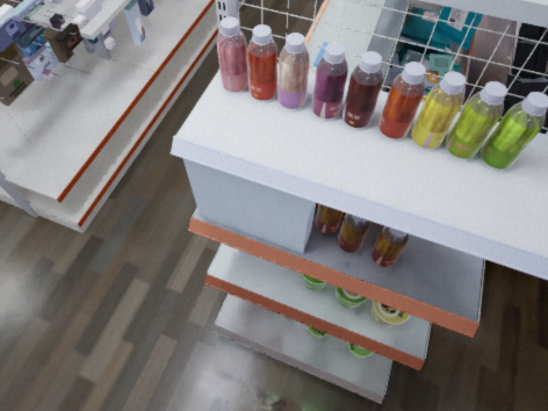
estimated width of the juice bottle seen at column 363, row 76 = 6.1 centimeters.
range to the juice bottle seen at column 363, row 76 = 79.5 centimeters.
